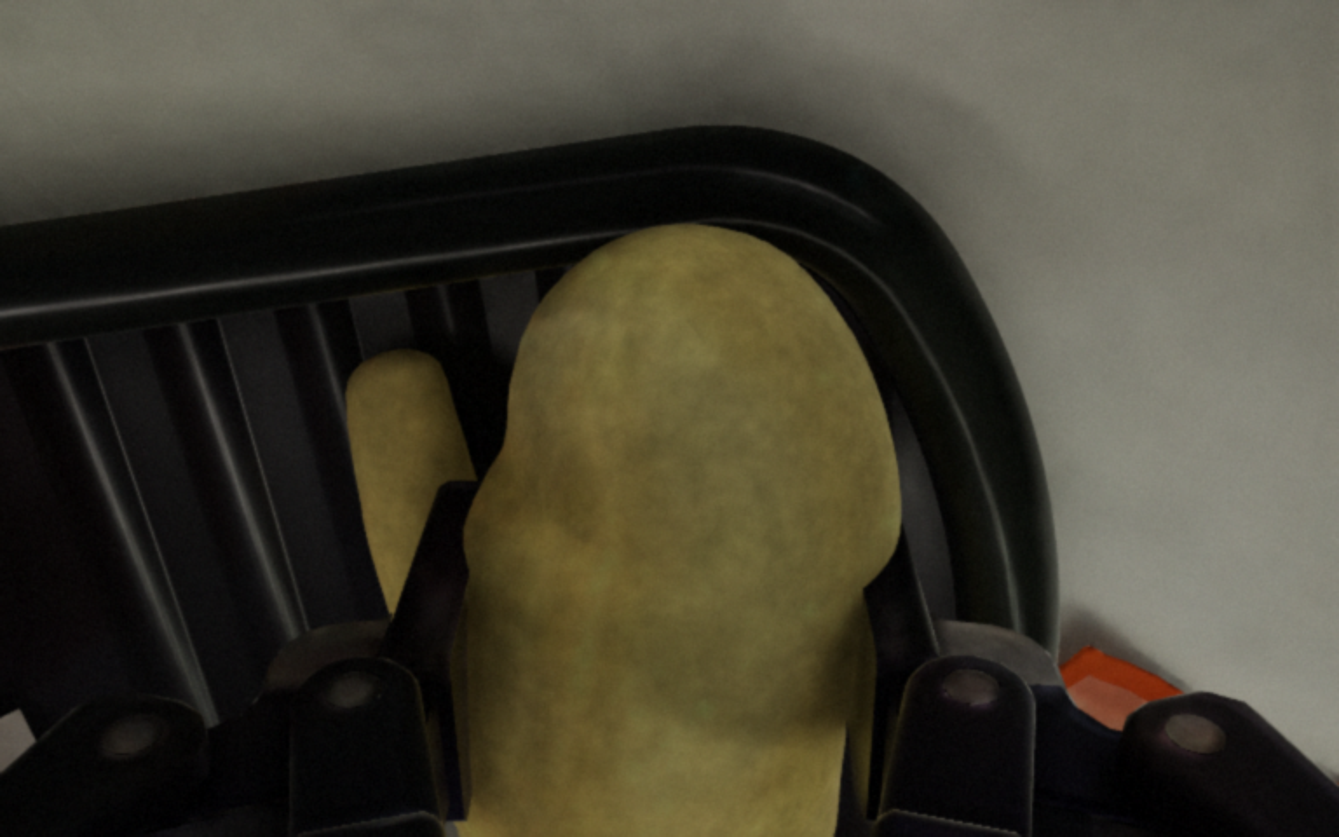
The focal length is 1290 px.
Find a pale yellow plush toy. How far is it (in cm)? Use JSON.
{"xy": [651, 499], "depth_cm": 12.5}
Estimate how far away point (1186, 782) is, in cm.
10.7
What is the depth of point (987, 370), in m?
0.155
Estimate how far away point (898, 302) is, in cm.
14.8
